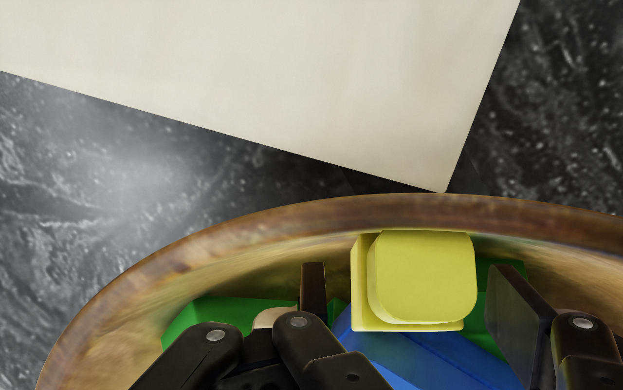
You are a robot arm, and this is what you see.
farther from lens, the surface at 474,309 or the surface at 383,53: The surface at 474,309
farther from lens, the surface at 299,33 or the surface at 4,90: The surface at 4,90
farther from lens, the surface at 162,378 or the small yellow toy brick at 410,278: The small yellow toy brick at 410,278
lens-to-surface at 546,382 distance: 125 mm
